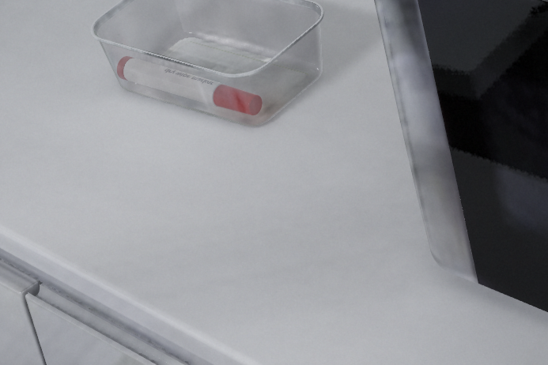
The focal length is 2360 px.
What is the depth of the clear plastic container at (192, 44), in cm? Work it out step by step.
Physical span ≈ 18.1 cm
Edge pixels: (97, 18), (320, 73)
Span in the image = √((320 - 97)² + (73 - 18)²) = 230 px
Depth = focal length · physical span / span in the image = 2360 · 18.1 / 230 = 185.7 cm
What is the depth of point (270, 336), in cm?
150.9
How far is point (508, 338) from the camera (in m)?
1.458
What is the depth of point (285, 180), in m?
1.654
